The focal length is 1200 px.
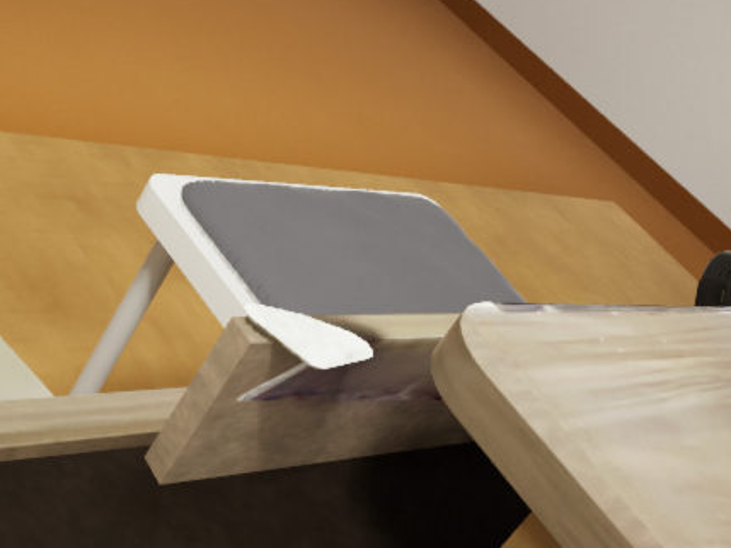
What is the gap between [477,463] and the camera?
2.316 ft

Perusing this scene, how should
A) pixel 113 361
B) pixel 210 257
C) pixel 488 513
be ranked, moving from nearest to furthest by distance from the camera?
pixel 488 513 < pixel 210 257 < pixel 113 361

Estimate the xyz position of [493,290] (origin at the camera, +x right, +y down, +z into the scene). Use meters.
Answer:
(0.132, 0.017, 1.248)

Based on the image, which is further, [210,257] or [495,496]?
[210,257]

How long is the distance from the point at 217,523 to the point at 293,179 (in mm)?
1851

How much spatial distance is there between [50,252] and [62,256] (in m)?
0.019

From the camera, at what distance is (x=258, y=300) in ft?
3.353

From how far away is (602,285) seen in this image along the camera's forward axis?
2.808 meters

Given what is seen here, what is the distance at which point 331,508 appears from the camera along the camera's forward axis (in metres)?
0.599

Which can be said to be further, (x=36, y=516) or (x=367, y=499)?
(x=367, y=499)

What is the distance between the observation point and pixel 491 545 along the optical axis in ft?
2.126

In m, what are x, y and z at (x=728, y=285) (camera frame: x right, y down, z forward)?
(0.316, 0.010, 1.065)

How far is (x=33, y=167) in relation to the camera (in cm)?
188.4

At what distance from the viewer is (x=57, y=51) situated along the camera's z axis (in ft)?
7.420

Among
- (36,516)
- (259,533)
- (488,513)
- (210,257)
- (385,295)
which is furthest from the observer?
(385,295)

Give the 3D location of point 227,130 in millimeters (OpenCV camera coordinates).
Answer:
(-277, -289, 2392)

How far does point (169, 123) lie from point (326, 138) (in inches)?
18.00

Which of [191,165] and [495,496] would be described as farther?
[191,165]

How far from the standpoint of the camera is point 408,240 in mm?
1233

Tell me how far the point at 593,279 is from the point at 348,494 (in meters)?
2.257

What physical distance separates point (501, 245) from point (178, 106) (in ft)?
2.595

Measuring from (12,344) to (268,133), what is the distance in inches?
42.07

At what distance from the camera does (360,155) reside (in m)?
2.657
